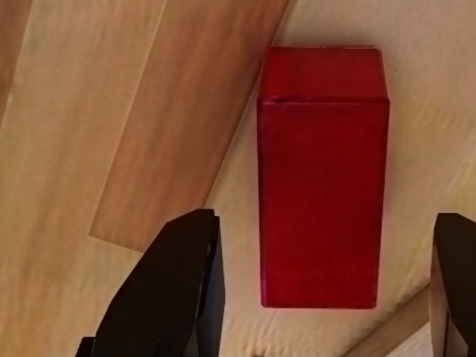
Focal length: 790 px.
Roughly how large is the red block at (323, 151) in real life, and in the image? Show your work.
True size ≈ 6.6 cm
Endpoints: (323, 47), (323, 309)
Size in pixels = 309 - 47 = 262 px
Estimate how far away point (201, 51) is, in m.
0.201
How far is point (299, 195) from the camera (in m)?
0.185
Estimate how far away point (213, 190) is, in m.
0.221
